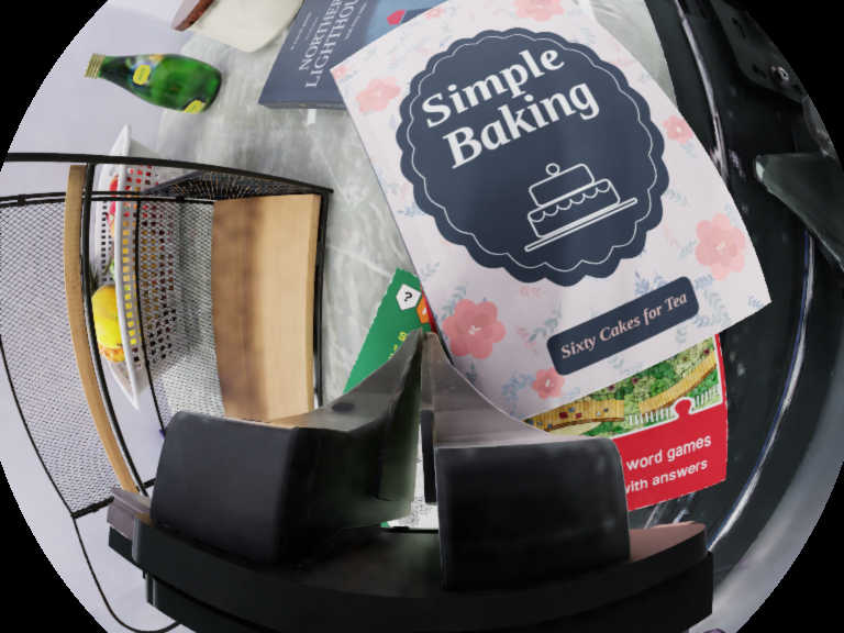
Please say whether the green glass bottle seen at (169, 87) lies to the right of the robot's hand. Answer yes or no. No.
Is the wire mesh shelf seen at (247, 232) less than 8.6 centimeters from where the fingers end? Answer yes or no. No.
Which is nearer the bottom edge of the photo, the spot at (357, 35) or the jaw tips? The jaw tips.
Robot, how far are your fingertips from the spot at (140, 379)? 36.1 centimeters.
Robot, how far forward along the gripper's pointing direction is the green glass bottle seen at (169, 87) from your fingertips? 23.6 centimeters.
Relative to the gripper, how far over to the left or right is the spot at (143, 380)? Left 33.4 centimeters.
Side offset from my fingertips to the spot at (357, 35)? Left 4.6 centimeters.
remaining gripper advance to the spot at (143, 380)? 1.1 centimeters.
